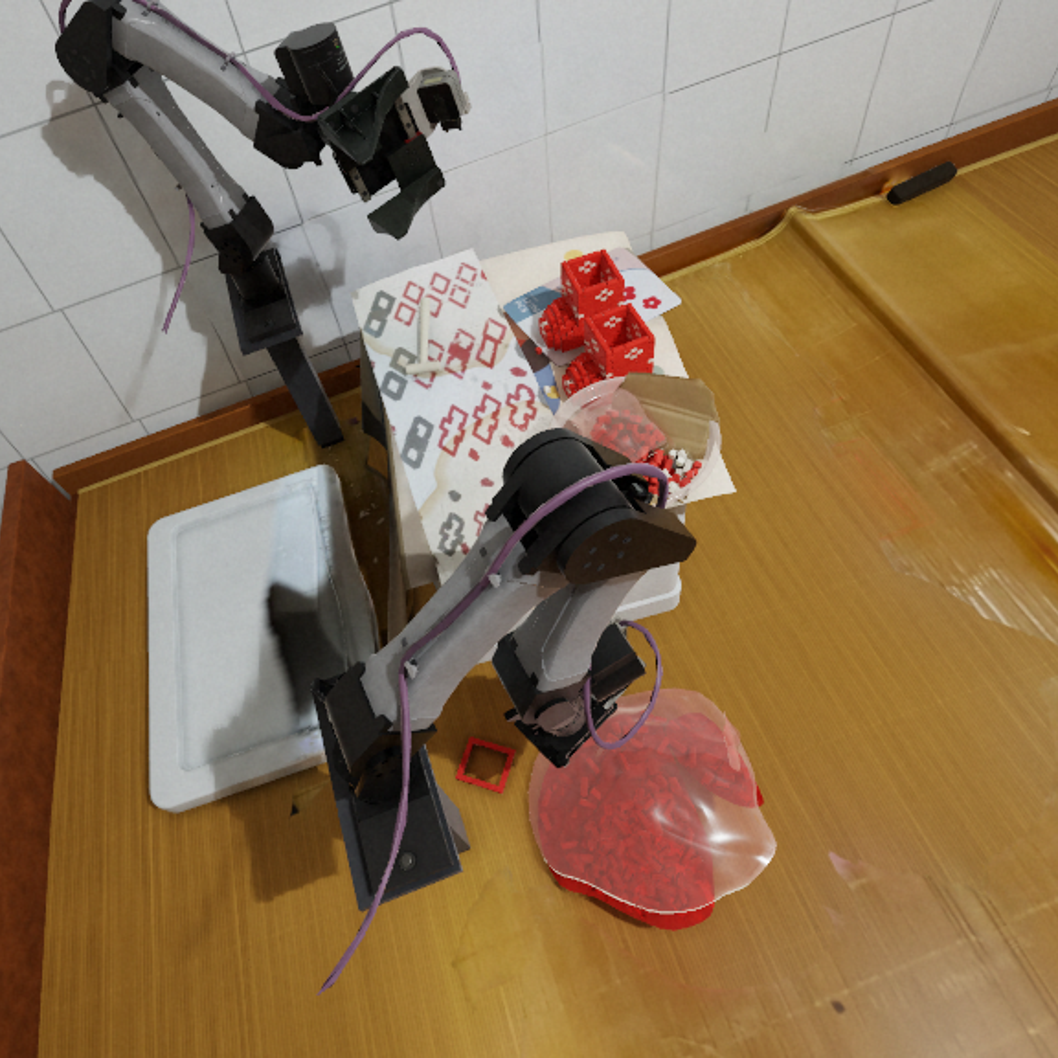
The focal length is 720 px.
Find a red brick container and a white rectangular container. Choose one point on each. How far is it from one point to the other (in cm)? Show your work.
Red brick container: at (597, 274), depth ≈ 97.7 cm
White rectangular container: at (241, 687), depth ≈ 114.6 cm
Offset across the image ≈ 80.3 cm
Depth offset = 114.6 - 97.7 = 16.9 cm
Total distance = √(offset across the image² + depth offset²) = √(80.3² + 16.9²) = 82.1 cm
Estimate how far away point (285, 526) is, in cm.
131.0
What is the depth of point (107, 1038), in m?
0.927
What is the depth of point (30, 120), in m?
1.007
